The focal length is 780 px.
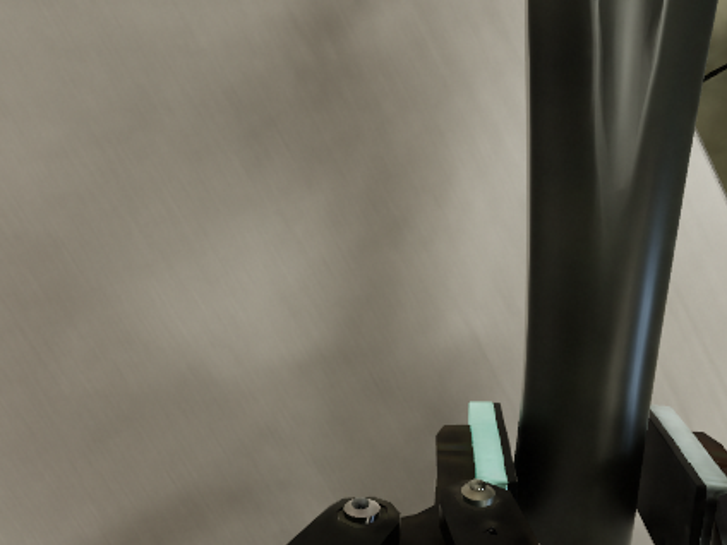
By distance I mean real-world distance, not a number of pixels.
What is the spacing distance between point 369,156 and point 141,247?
7.1cm

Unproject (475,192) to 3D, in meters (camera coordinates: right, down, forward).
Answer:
(0.031, -0.021, 0.215)

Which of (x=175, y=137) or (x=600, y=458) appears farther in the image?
(x=175, y=137)

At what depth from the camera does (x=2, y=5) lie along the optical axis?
0.707ft

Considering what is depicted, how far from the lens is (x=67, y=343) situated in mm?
234

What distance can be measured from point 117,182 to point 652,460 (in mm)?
159

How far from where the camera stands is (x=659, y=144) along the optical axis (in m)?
0.124

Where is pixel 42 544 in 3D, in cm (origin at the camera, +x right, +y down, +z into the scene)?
(-10.4, 8.9, 25.0)

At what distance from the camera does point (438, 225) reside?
0.714 feet

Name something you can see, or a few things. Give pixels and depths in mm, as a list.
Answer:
- black frying pan (594, 328): 133 mm

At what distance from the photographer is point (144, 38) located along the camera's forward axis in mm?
214

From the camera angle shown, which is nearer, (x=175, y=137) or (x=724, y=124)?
(x=175, y=137)

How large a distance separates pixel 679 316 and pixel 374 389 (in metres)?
0.089

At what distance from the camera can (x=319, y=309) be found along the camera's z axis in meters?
0.225

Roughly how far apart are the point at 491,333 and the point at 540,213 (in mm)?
96

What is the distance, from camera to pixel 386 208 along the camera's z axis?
218mm

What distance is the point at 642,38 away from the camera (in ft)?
0.392
